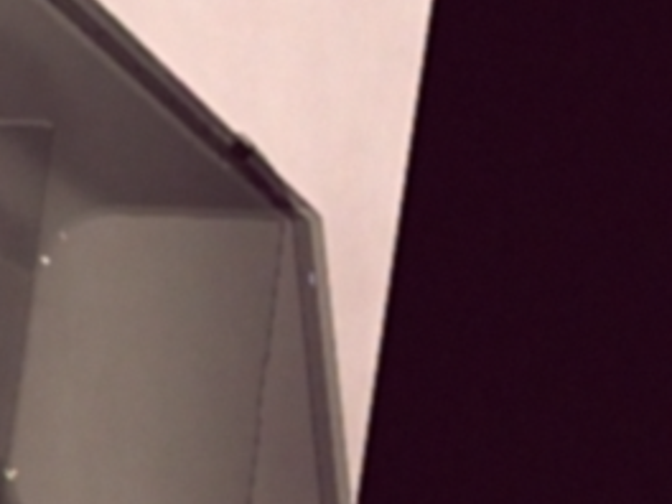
Depth of point (x=388, y=141) from the viewer? Say it as you would aloud.
Six hundred twenty-two millimetres
Point (x=347, y=187) to point (x=390, y=42), how far? Say it as you would aloud.
Fifty-five millimetres
What is the depth value of point (x=286, y=159)? Say it as you would aloud.
Five hundred twenty-eight millimetres
Could you estimate how far point (x=235, y=92) is from the camera? Say it as you would aloud.
Four hundred eighty-seven millimetres
From the camera's viewpoint, is point (x=390, y=42) closer in than point (x=301, y=75)?
No
Along the viewing direction, how far away is point (x=347, y=187)? Say it as you would aloud.
Five hundred eighty-three millimetres
Based on this photo, what's the distance between point (x=355, y=110) and point (x=235, y=92)? Say it as you would aloud.
One hundred three millimetres
